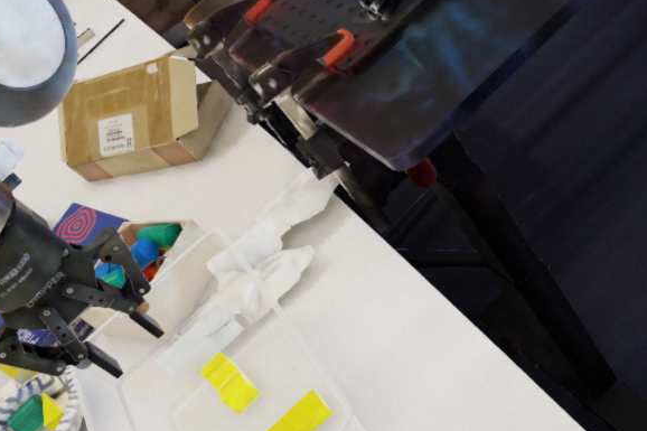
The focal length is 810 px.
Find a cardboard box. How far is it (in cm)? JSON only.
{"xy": [127, 122], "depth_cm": 117.1}
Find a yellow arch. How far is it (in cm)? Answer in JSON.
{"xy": [243, 392], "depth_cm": 79.1}
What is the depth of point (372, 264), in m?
0.84
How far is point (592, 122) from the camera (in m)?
1.94
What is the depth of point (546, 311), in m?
1.22
